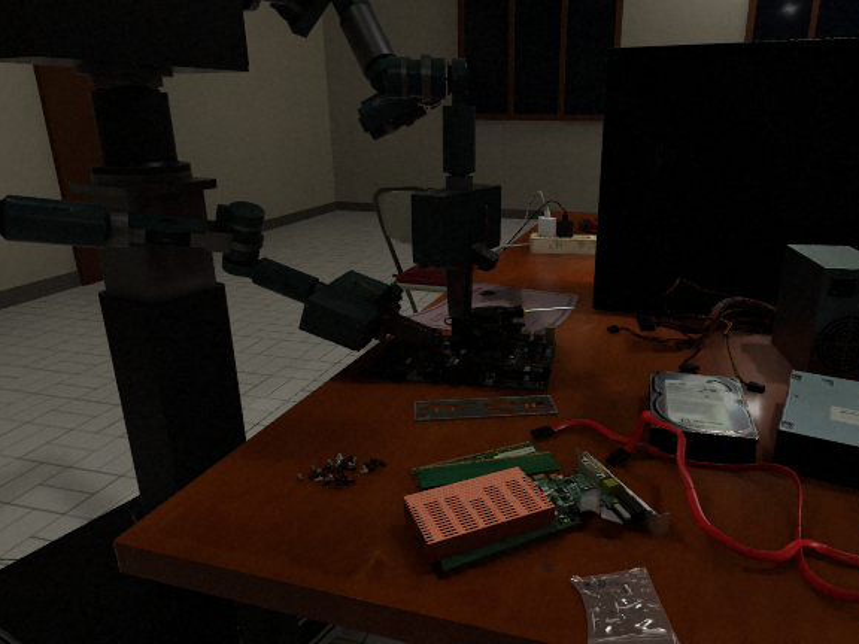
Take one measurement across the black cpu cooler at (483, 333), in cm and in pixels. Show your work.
True size ≈ 9.3 cm
Edge pixels: (452, 331), (520, 336)
Size in the image = sqrt((520 - 452)^2 + (336 - 331)^2) = 68 px
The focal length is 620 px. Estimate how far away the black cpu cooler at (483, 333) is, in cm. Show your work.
Depth = focal length * true size / size in the image = 620 * 9.3 / 68 = 84.8 cm
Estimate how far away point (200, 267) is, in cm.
99.0
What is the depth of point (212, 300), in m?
1.009
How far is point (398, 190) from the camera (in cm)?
234.4
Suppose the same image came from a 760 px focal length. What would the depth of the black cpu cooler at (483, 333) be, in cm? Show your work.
Depth = focal length * true size / size in the image = 760 * 9.3 / 68 = 103.9 cm
